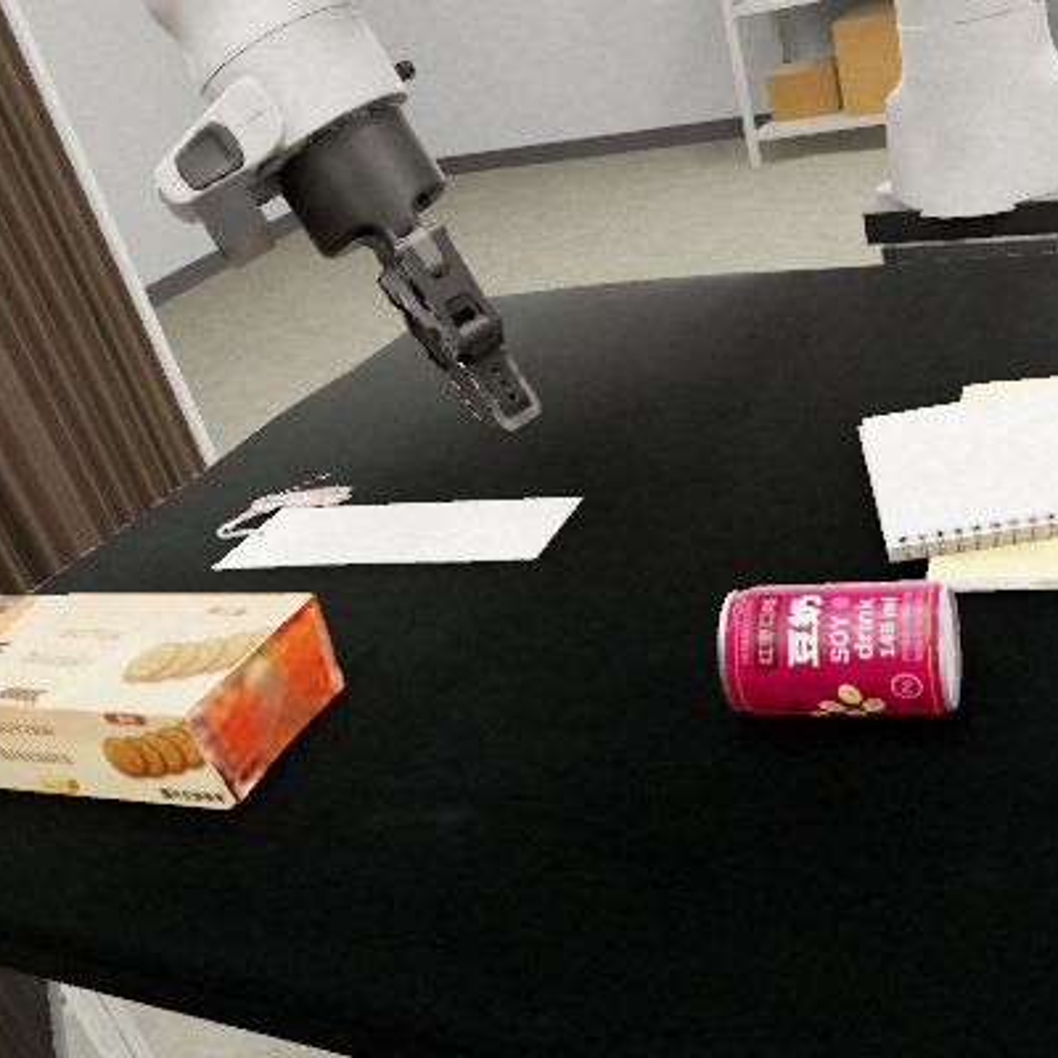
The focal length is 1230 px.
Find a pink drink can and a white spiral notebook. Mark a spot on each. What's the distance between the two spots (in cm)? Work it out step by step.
Pink drink can: at (887, 644), depth ≈ 45.7 cm
White spiral notebook: at (1056, 464), depth ≈ 60.0 cm
Difference in the image plane ≈ 12.9 cm
Depth difference = 60.0 - 45.7 = 14.3 cm
Total distance = sqrt(difference in the image plane^2 + depth difference^2) = sqrt(12.9^2 + 14.3^2) = 19.3 cm
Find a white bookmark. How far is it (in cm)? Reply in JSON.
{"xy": [310, 540], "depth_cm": 73.7}
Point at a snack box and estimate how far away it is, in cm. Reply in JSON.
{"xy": [152, 707], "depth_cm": 50.9}
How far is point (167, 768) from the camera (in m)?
0.52
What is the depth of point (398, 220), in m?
0.60
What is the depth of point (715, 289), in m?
0.99
